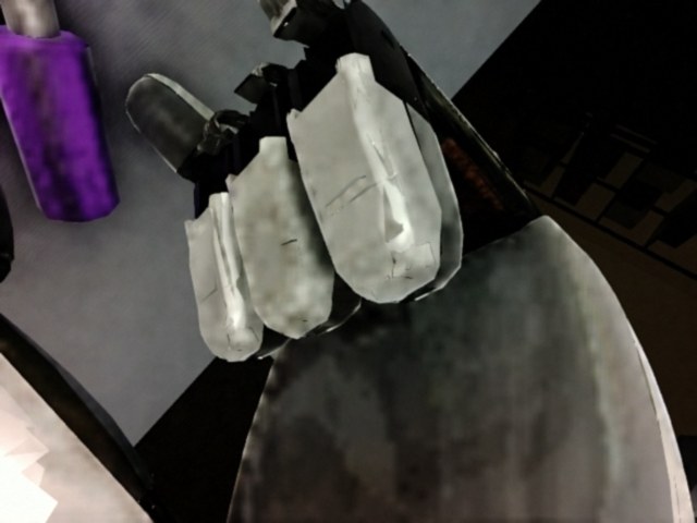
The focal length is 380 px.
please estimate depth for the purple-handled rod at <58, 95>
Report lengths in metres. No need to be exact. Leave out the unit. 0.09
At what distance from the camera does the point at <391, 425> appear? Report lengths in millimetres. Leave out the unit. 66
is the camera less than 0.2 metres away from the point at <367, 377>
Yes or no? yes
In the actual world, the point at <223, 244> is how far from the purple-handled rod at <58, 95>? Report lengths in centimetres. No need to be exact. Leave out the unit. 6
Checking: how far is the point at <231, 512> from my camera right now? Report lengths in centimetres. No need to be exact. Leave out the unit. 9
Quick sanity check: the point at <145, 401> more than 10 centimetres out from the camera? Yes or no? yes
